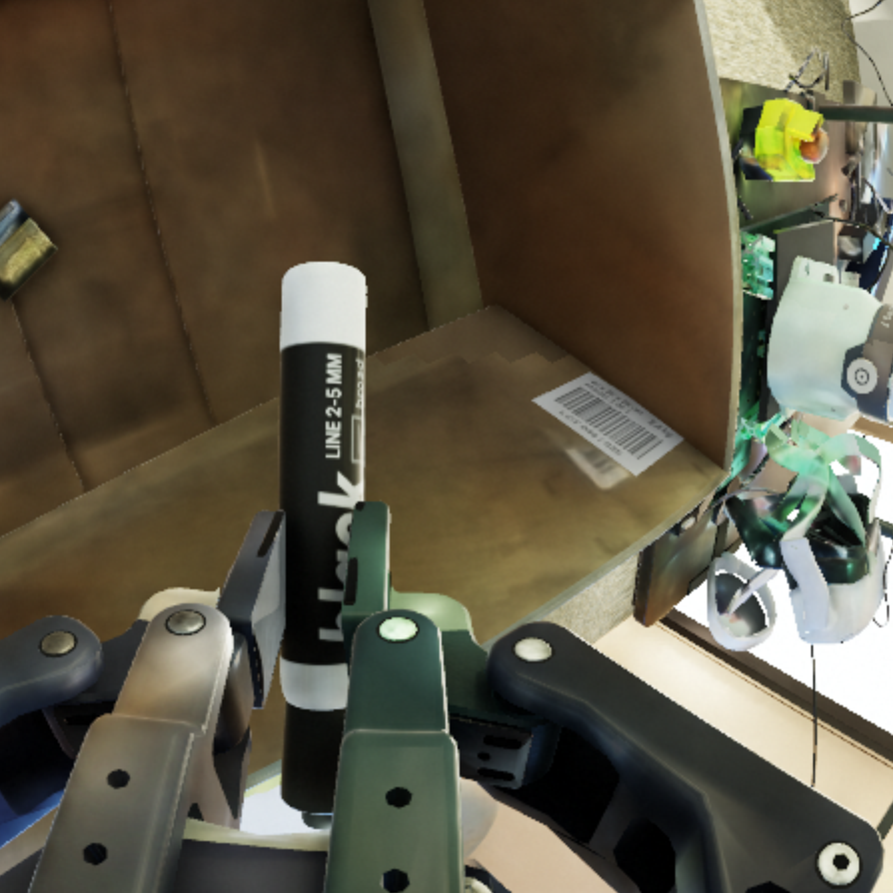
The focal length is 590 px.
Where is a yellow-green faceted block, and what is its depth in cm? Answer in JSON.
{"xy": [782, 134], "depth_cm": 42.0}
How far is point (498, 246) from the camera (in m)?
0.329
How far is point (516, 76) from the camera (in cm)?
26.3
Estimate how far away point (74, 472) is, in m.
0.344
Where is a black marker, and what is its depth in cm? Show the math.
Pixel: (322, 520)
Opposite edges: (278, 485), (363, 485)
Apparent size = 363 - 278 = 85 px
Real size ≈ 1.7 cm
Distance = focal length · real size / apparent size = 590 · 1.7 / 85 = 11.8 cm
